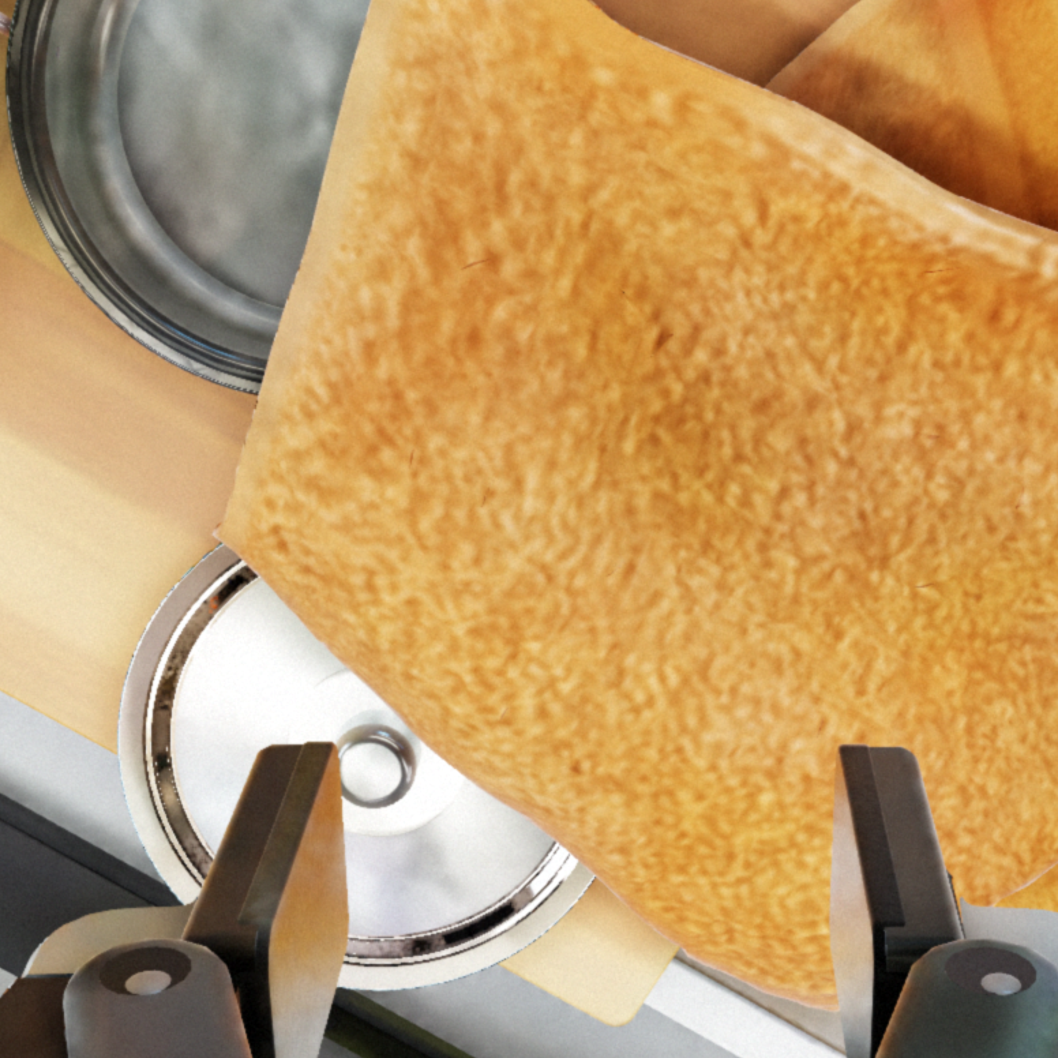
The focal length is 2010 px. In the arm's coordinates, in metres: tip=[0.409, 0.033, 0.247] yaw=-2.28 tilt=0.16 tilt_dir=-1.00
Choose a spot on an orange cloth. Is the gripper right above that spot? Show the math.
Orange cloth: pixel (844, 469)
Going straight down, the gripper lands at: (572, 541)
Error right in the picture ≈ 0.048 m
Error up in the picture ≈ 0.011 m
Picture right, in the arm's axes = (cos(yaw), sin(yaw)) = (cos(-2.28), sin(-2.28)) = (-0.651, -0.759)
Picture up, in the arm's axes = (-sin(yaw), cos(yaw)) = (0.759, -0.651)
Move = error right * picture right + error up * picture up = 0.048 * (-0.651, -0.759) + 0.011 * (0.759, -0.651) = (-0.023, -0.044) m
New position = tip + move = (0.409, 0.033) + (-0.023, -0.044) = (0.386, -0.011) m
Distance to move = sqrt((-0.023)^2 + (-0.044)^2) = 0.050 m
Lined up (within 0.02 m)? 0.050 >= 0.02, so no
